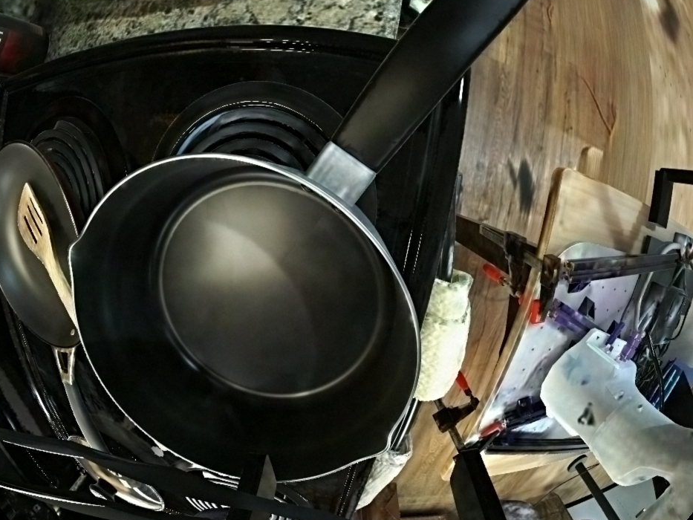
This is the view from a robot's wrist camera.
(1) how much to nudge the hand left or right for pixel <302, 420>
Measure in inches. Number only. Use signs: + is right.
Solution: -1.7
(2) on the wrist cam picture how far up or down is pixel <102, 193> from where the fingers aim
Measure in inches. Number only. Positive means up.
Solution: 4.2
(3) Determine the axial distance between the fingertips and the stove burner coil at <255, 127>. Measure in inches. Number only.
Solution: 5.1
(4) Need to know: does aligning with the wooden utensil require a leftward move of the jaws?
Solution: Yes.
(5) How far should I advance the hand so its fingertips are level with the dark pot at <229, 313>? Measure in inches. Number only.
Solution: 5.0
(6) my fingertips and pixel <160, 459>, less than 8.5 inches apart?
Solution: No.
